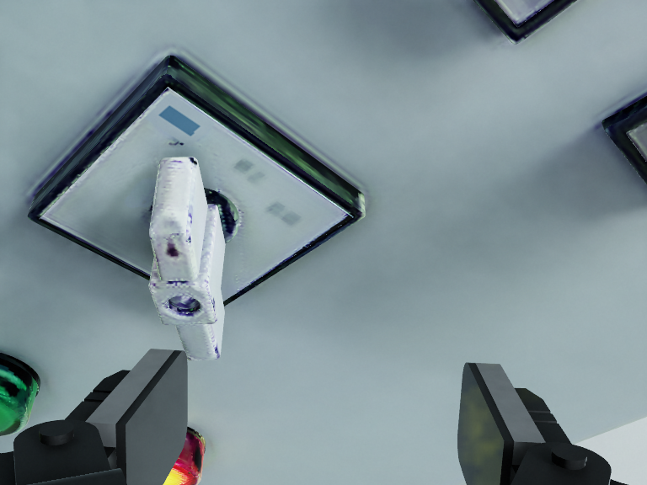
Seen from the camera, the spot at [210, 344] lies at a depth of fifteen centimetres.
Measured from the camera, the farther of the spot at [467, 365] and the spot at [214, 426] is the spot at [214, 426].
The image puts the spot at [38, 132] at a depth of fifteen centimetres.
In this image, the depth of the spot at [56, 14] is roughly thirteen centimetres.
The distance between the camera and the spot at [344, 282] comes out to eighteen centimetres.
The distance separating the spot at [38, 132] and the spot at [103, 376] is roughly nine centimetres.
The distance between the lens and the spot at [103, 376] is twenty-two centimetres.
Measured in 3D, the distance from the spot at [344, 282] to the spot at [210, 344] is four centimetres.
